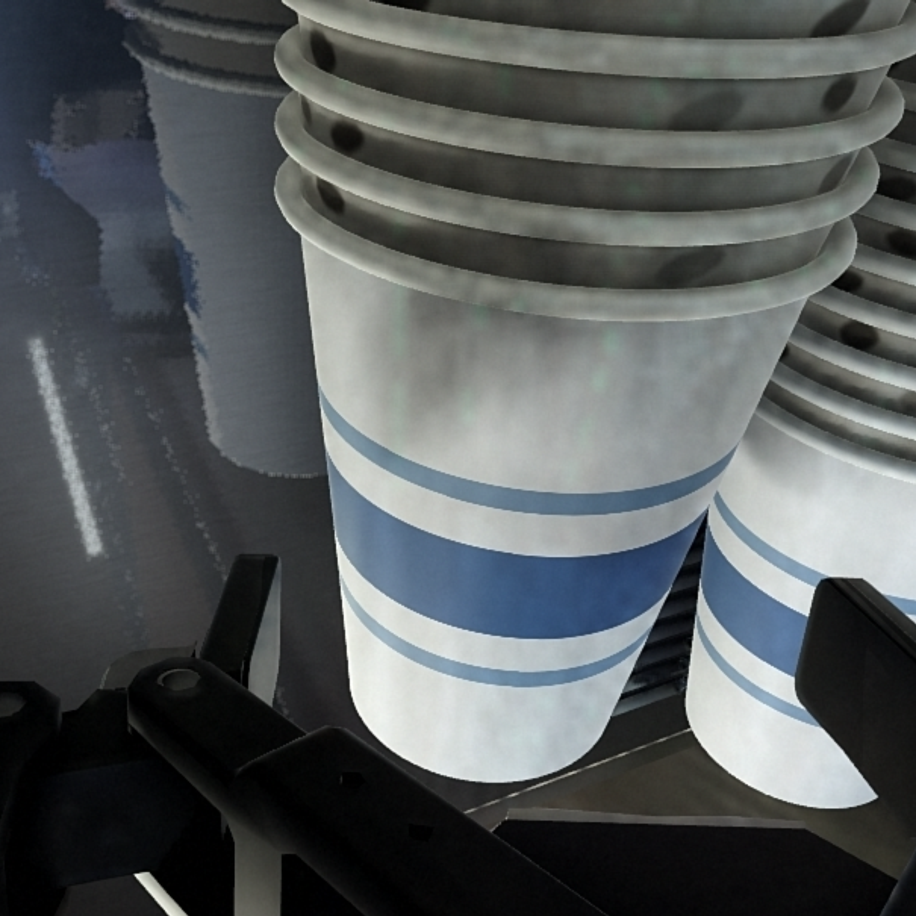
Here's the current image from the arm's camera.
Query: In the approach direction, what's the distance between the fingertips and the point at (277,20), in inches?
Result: Approx. 1.8 inches.
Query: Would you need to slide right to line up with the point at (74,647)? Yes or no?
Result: No.
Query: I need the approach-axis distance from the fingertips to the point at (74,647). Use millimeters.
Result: Approx. 62 millimeters.
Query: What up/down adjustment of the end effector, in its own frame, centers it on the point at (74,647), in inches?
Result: 1.9 inches down.
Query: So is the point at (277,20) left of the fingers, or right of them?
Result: Left.
